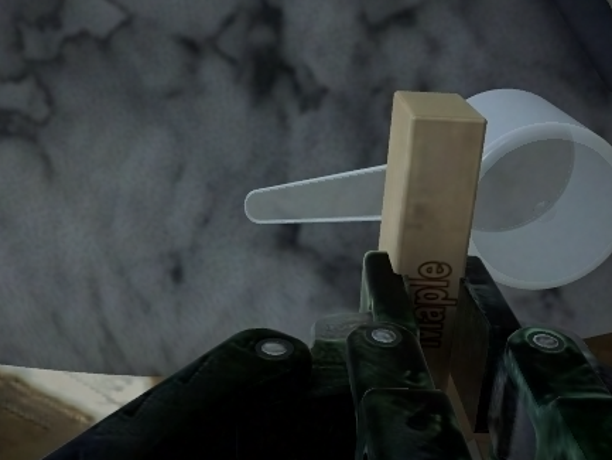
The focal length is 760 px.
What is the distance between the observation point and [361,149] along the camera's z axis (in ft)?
0.769

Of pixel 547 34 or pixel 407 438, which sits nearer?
pixel 407 438

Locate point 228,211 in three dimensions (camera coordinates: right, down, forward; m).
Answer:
(-0.025, -0.006, 0.241)

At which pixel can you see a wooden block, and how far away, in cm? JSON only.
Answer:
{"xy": [448, 136], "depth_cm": 14.4}

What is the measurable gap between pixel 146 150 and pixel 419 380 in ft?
0.483

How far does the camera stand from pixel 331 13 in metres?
0.221

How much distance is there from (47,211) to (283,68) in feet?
0.290

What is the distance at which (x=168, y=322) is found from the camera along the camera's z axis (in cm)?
25.5

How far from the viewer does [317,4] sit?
0.220 m

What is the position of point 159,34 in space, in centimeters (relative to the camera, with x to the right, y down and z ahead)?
(-4.3, -5.7, 22.2)

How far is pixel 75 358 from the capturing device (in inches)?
10.22

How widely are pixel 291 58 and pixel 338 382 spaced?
0.424 ft

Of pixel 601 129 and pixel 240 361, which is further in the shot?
pixel 601 129

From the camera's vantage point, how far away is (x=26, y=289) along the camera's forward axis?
0.250m

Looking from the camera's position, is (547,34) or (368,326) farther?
(547,34)

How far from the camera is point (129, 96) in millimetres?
229

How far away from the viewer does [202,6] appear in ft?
0.721

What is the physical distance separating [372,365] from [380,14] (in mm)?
135
